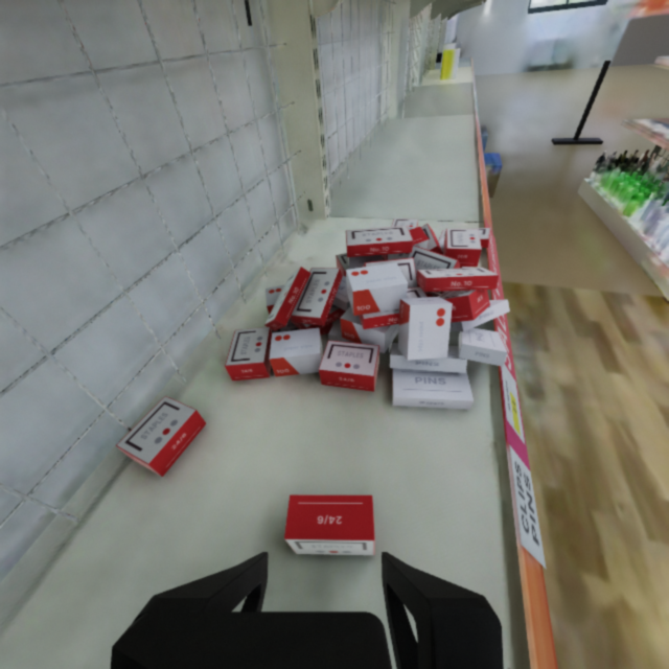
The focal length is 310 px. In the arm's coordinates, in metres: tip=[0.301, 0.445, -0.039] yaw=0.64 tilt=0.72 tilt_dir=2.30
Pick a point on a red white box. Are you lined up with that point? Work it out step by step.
Red white box: at (314, 514)
Going straight down, the gripper lands at: (333, 581)
Offset right in the picture ≈ -0.008 m
Offset up in the picture ≈ 0.027 m
Picture right, in the arm's axes = (cos(yaw), sin(yaw)) = (cos(0.64), sin(0.64)) = (0.802, 0.597)
Picture up, in the arm's axes = (-sin(yaw), cos(yaw)) = (-0.597, 0.802)
Move = offset right × picture right + offset up × picture up = -0.008 × (0.802, 0.597) + 0.027 × (-0.597, 0.802) = (-0.023, 0.017) m
New position = tip + move = (0.301, 0.445) + (-0.023, 0.017) = (0.278, 0.462) m
Length of the move = √((-0.023)² + 0.017²) = 0.029 m
Lined up (within 0.02 m)? 0.029 ≥ 0.02, so no
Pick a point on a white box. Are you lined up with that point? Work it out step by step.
White box: at (435, 317)
Going straight down, the gripper lands at: (333, 581)
Offset right in the picture ≈ 0.093 m
Offset up in the picture ≈ 0.170 m
Picture right, in the arm's axes = (cos(yaw), sin(yaw)) = (cos(0.64), sin(0.64)) = (0.802, 0.597)
Picture up, in the arm's axes = (-sin(yaw), cos(yaw)) = (-0.597, 0.802)
Move = offset right × picture right + offset up × picture up = 0.093 × (0.802, 0.597) + 0.170 × (-0.597, 0.802) = (-0.027, 0.192) m
New position = tip + move = (0.301, 0.445) + (-0.027, 0.192) = (0.274, 0.637) m
Length of the move = √((-0.027)² + 0.192²) = 0.194 m
Lined up (within 0.02 m)? 0.194 ≥ 0.02, so no
